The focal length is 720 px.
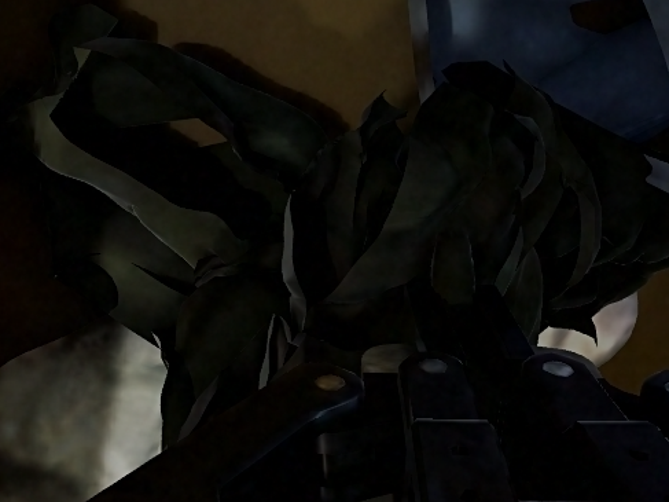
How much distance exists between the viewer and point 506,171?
167 millimetres

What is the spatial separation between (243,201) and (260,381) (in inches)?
4.12

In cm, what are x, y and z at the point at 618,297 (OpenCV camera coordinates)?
(10.4, 1.7, 27.0)

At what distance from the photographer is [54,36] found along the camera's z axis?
0.225 metres

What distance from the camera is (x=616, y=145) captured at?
0.236 m

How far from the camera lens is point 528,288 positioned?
0.215m

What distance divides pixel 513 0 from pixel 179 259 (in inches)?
6.21

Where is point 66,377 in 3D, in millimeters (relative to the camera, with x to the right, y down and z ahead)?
(-110, 52, 291)

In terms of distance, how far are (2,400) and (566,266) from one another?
22.2cm

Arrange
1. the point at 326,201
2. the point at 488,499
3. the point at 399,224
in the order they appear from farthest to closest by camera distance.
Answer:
1. the point at 326,201
2. the point at 399,224
3. the point at 488,499

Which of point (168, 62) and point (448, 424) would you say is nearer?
point (448, 424)

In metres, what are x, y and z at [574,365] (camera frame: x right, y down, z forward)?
(0.042, 0.020, 0.127)

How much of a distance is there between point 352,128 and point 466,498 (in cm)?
21.1

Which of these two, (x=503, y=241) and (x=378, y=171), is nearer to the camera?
(x=503, y=241)

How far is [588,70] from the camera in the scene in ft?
0.907

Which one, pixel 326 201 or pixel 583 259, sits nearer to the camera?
pixel 326 201

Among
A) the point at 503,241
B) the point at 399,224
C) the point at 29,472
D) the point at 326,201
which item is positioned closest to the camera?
the point at 399,224

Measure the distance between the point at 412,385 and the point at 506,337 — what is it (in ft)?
0.104

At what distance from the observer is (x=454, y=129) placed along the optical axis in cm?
16.7

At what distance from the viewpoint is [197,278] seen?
0.799 feet

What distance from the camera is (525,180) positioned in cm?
17.1

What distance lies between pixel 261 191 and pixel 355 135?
3.40 inches

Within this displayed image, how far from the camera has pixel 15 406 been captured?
28.3cm
